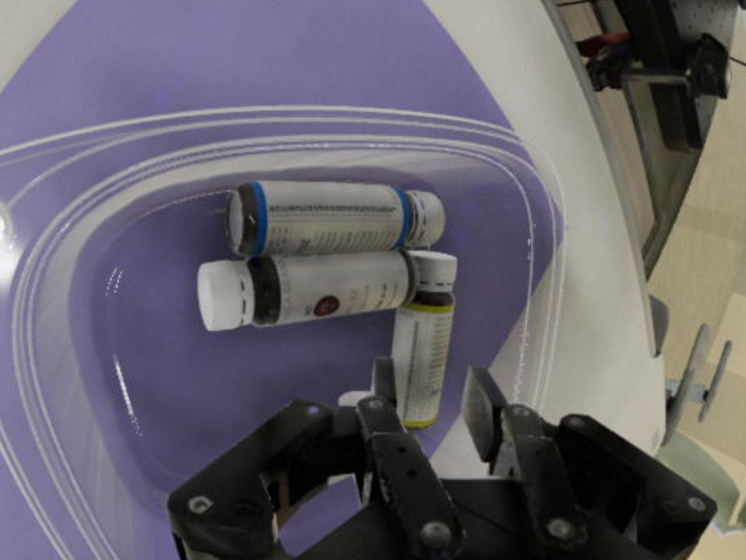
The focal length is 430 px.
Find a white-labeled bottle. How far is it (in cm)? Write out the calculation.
Position in the image: (394, 269)
Edge pixels: (331, 252), (335, 316)
Span in the image = sqrt((335 - 331)^2 + (316 - 252)^2) = 64 px
Physical span ≈ 2.2 cm
Distance from the camera = focal length * physical span / span in the image = 430 * 2.2 / 64 = 14.8 cm
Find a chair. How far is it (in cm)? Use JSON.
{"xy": [716, 483], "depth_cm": 103.4}
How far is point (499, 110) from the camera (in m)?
0.184
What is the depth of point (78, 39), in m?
0.087
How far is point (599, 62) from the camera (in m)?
0.271
